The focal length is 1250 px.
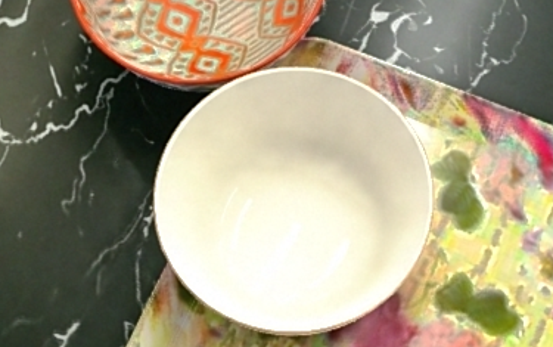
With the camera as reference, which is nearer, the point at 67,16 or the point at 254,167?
the point at 254,167

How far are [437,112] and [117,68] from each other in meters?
0.157

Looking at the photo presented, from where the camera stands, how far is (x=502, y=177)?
0.581m

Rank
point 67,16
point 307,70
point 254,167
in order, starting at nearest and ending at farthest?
point 307,70 → point 254,167 → point 67,16

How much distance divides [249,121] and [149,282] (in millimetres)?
88

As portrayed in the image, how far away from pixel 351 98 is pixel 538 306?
12.7 centimetres

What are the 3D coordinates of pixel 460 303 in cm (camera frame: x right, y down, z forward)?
(8.3, 5.8, 56.1)

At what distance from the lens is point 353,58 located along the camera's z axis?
1.944 feet

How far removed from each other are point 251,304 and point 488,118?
14.3cm

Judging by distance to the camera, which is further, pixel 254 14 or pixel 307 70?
pixel 254 14

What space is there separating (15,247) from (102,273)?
43 mm

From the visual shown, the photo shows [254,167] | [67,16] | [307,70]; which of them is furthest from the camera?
[67,16]

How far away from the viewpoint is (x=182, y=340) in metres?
0.559

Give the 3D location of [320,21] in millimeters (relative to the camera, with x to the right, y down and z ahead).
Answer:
(22, -75, 618)

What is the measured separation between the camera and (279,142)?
0.570 metres

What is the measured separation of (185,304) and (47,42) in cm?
15.3

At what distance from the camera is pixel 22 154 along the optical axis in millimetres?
598

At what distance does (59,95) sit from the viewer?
1.997 ft

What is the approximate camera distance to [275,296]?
1.814 ft

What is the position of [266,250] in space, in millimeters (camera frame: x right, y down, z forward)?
(-5, 35, 564)

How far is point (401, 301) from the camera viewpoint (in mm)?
562

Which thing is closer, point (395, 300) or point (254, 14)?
point (395, 300)

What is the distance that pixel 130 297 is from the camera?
22.51 inches
